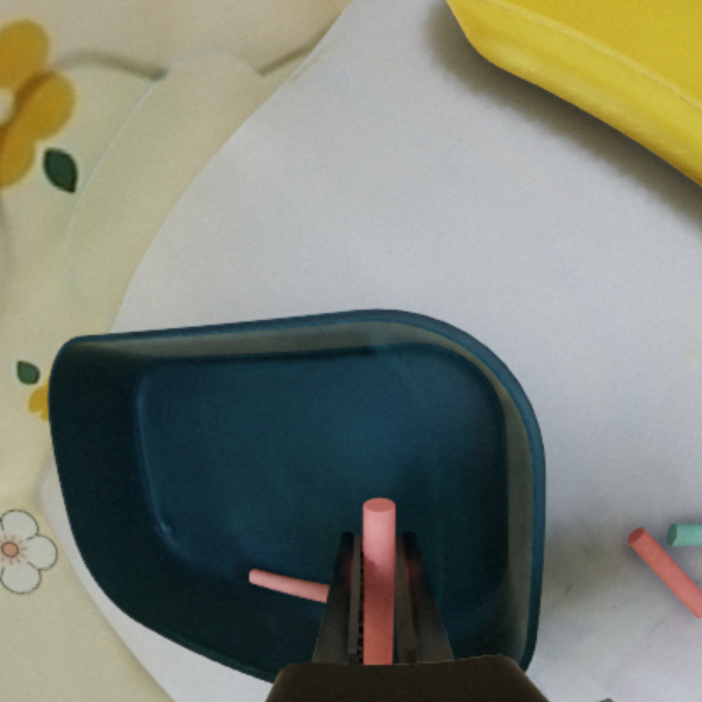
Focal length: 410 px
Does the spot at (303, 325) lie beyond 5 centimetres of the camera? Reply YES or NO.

YES

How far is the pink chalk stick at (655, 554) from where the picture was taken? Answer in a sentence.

Seen from the camera, the pink chalk stick at (655, 554) lies at a depth of 13.0 centimetres.

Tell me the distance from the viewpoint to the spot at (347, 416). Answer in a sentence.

The distance from the camera to the spot at (347, 416) is 18.6 centimetres.

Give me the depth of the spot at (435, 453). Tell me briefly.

The depth of the spot at (435, 453) is 17.2 centimetres.

